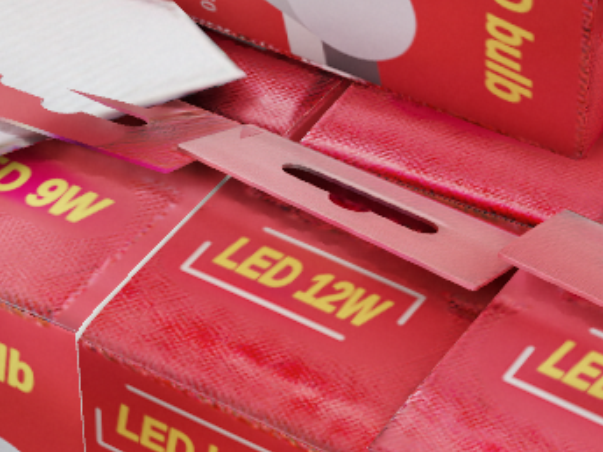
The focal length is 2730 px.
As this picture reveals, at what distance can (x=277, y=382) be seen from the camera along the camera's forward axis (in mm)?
425

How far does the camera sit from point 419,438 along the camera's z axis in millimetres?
415

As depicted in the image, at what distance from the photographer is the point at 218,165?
0.445 metres

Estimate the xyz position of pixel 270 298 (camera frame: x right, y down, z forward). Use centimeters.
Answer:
(-0.5, 1.2, 43.8)

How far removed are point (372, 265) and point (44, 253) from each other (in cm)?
5.3

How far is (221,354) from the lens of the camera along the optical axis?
0.429m

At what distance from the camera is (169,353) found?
16.91 inches

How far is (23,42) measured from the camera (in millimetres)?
479

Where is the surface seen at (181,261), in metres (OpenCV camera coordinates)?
(-0.020, 0.006, 0.445)

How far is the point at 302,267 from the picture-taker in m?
0.444

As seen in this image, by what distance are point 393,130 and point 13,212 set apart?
2.72 inches

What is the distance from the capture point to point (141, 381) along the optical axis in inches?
16.92

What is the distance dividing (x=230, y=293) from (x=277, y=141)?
0.037 m

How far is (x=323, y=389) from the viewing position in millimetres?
424

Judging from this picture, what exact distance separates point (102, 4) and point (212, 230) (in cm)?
6.0

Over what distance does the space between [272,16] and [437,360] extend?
0.083m

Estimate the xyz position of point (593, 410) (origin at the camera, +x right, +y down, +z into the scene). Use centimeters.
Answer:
(4.5, 2.8, 41.8)

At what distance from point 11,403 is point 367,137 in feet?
0.255
